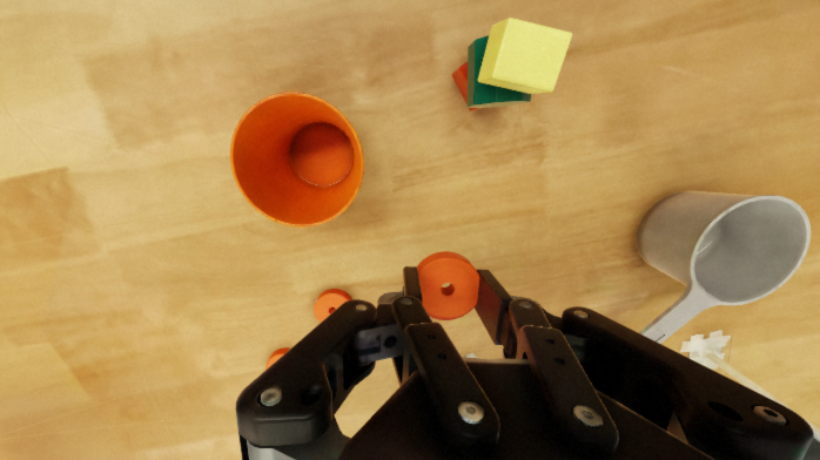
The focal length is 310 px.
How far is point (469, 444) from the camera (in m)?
0.063
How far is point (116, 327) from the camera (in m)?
0.298
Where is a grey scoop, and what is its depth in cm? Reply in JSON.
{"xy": [730, 271], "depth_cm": 26.1}
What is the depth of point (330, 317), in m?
0.109
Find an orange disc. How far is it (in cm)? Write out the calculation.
Position in the image: (455, 299)
Edge pixels: (444, 251), (455, 319)
Apparent size = sqrt((455 - 444)**2 + (319 - 251)**2) = 69 px
True size ~ 3.8 cm
Depth = focal length * true size / apparent size = 310 * 3.8 / 69 = 17.1 cm
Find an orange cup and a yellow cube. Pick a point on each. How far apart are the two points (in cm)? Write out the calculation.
Orange cup: at (297, 177), depth ~ 25.5 cm
Yellow cube: at (522, 46), depth ~ 15.3 cm
Difference across the image ~ 15.0 cm
Depth difference = 25.5 - 15.3 = 10.2 cm
Distance = sqrt(difference across the image**2 + depth difference**2) = sqrt(15.0**2 + 10.2**2) = 18.1 cm
